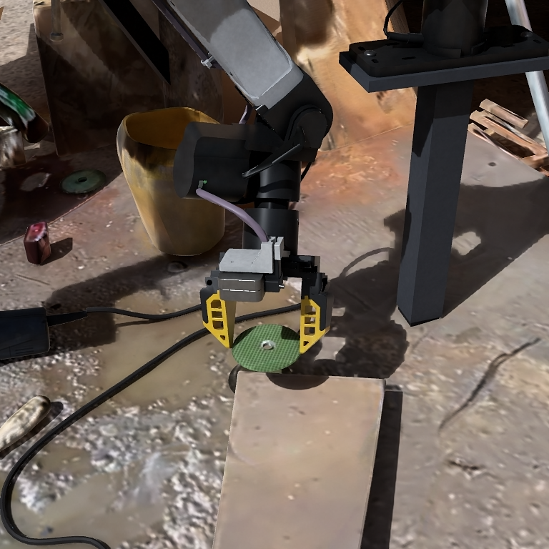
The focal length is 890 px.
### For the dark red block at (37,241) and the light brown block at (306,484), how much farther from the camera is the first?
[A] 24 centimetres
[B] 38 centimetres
B

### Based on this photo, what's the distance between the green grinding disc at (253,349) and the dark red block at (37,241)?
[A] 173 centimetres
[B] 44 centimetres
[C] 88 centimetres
B

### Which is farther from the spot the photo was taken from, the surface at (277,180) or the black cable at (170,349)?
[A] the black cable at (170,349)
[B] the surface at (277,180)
A

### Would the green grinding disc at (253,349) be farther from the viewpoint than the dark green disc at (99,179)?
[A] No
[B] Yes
A

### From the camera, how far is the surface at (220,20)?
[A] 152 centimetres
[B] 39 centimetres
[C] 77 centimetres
C

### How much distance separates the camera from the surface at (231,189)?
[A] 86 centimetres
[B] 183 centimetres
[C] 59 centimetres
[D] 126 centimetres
A

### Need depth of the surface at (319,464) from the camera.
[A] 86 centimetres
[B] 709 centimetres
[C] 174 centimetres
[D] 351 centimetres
A

